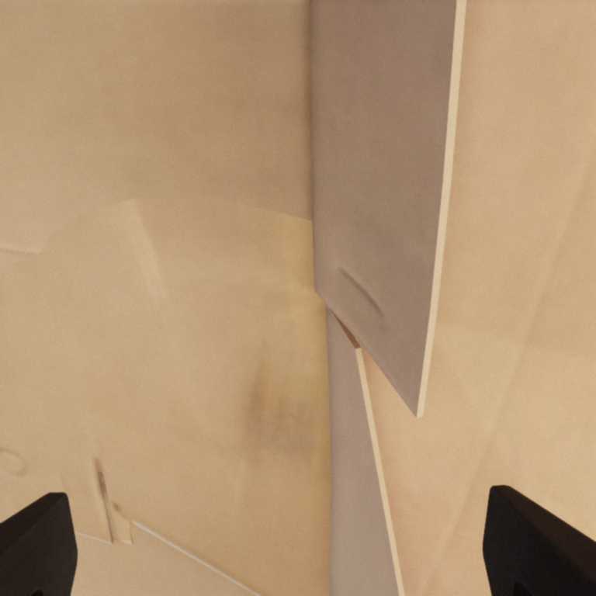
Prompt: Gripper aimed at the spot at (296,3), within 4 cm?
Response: No

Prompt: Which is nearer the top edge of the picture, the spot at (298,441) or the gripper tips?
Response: The spot at (298,441)

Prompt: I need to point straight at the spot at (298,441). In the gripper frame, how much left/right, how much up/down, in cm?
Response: Right: 0.5 cm / down: 7.3 cm

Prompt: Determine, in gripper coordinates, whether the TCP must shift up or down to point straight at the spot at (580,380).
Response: Down

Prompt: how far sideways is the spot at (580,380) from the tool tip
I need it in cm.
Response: Right: 8.8 cm

